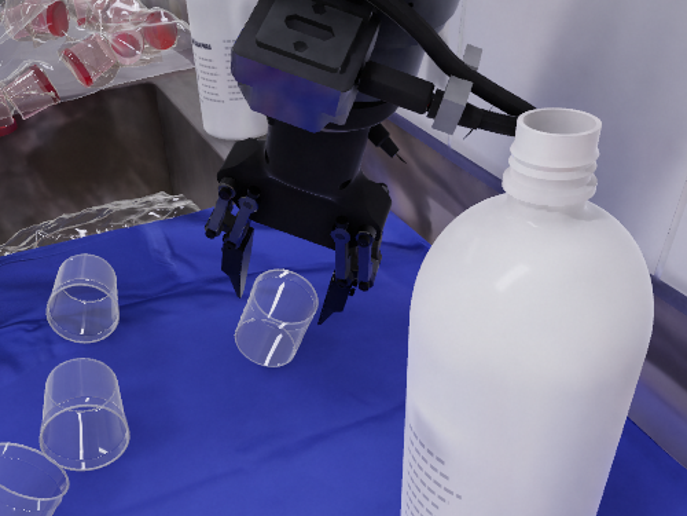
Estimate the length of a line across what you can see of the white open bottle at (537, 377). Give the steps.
True span: about 8.1 cm
Edge pixels: (409, 338), (629, 406)
Span in the image = sqrt((629 - 409)^2 + (406 - 338)^2) = 230 px
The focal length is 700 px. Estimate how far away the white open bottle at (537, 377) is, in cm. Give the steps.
Distance = focal length * true span / span in the image = 700 * 8.1 / 230 = 24.7 cm
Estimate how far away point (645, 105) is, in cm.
35.9
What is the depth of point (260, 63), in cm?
22.7
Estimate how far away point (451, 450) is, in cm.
26.1
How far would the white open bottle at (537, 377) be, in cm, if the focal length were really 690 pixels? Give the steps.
Distance = focal length * true span / span in the image = 690 * 8.1 / 230 = 24.3 cm
